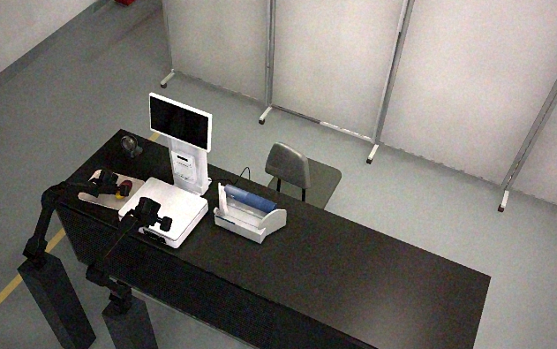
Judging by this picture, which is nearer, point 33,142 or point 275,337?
point 275,337

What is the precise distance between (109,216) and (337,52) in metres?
2.084

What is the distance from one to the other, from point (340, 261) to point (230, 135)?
81.86 inches

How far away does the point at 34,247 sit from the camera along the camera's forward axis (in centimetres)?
248.5

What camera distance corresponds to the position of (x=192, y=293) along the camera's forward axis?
2.930 m

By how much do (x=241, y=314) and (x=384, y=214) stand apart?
1.588 meters

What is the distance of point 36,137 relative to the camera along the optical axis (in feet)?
14.426

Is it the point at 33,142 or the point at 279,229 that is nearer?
the point at 279,229

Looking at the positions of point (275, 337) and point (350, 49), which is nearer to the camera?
point (275, 337)

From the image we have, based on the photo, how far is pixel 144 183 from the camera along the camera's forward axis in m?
3.005

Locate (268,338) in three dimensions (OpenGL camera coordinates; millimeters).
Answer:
(-52, -886, -2872)

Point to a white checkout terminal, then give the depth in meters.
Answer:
(190, 127), 2.597 meters

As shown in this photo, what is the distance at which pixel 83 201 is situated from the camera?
2.918 m

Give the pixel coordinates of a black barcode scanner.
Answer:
[131,150]

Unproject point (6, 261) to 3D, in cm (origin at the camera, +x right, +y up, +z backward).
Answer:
(-182.7, -58.1, -357.8)

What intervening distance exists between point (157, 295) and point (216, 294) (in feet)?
1.854

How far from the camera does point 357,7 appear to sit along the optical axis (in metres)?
3.654

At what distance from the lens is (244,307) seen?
275.3 cm

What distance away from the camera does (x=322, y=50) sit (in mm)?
4023
